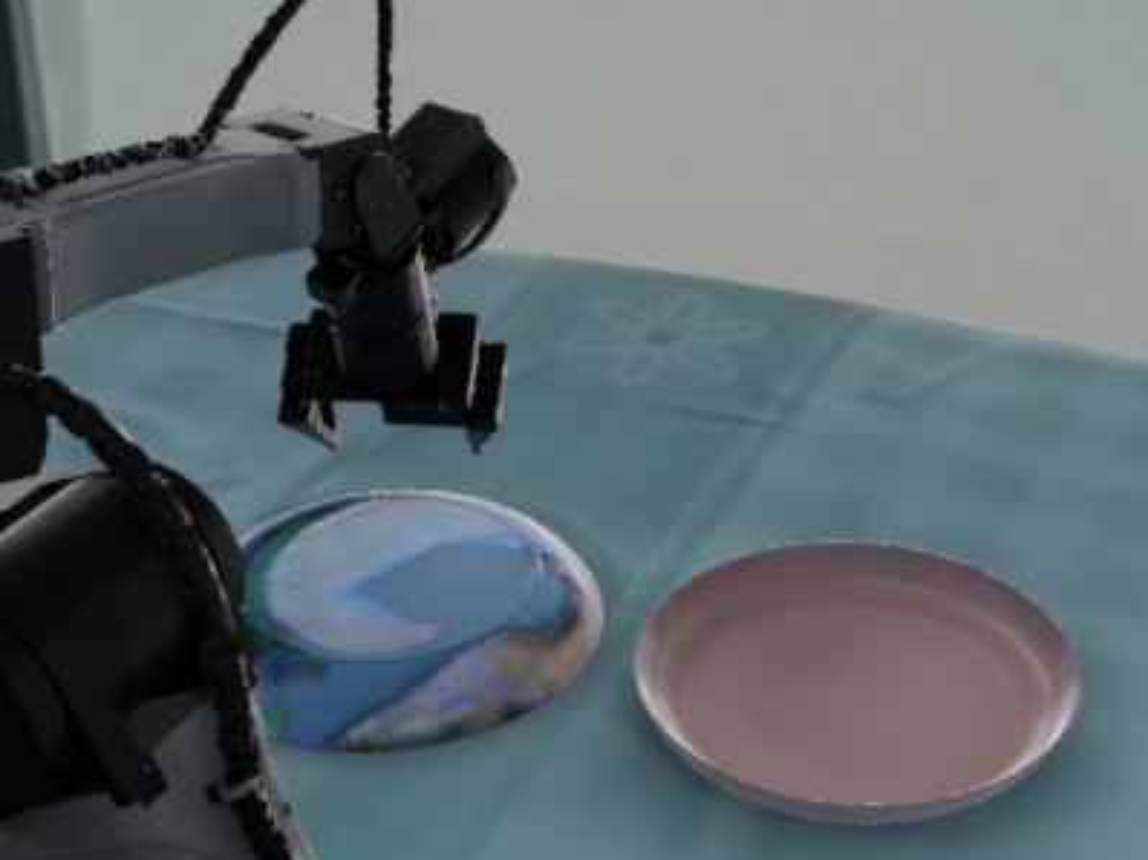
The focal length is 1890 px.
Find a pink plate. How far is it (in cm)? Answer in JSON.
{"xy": [970, 696], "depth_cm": 108.0}
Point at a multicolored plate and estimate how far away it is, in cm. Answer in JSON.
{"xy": [431, 593], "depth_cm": 111.2}
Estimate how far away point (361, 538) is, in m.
1.164
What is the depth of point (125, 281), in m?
0.879
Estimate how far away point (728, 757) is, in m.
1.026
